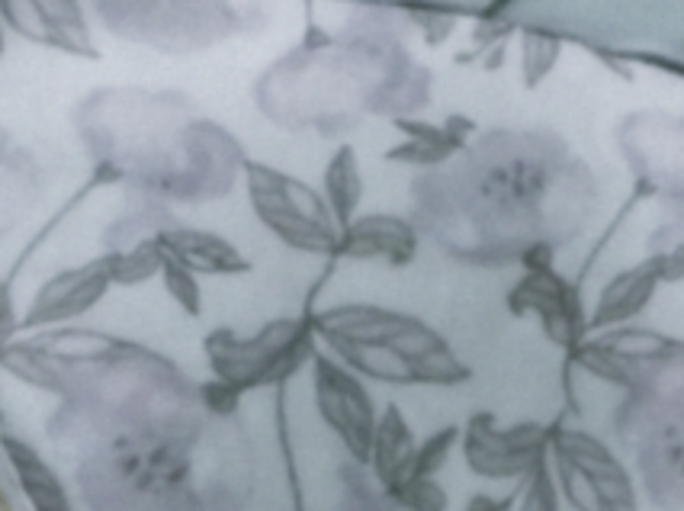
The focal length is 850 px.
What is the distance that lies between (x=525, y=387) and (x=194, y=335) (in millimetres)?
127

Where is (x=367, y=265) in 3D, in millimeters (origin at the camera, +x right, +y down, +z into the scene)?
(10, 4, 318)

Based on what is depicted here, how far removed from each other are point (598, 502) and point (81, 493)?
7.77 inches

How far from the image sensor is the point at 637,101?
350mm

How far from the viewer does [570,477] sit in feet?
1.03

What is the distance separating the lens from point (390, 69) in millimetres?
332

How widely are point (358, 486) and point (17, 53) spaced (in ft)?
0.68

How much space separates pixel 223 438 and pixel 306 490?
3.5cm

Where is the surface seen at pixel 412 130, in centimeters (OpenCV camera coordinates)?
(2.8, -5.0, 33.3)

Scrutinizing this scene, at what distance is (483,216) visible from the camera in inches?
13.02

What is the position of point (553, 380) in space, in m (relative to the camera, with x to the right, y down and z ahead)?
(0.083, 0.046, 0.321)

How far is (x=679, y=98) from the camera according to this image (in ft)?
1.16

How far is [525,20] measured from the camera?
0.34 meters

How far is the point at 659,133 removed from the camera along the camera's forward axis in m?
0.35

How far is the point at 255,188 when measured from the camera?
318mm

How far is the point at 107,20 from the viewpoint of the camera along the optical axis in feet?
1.01
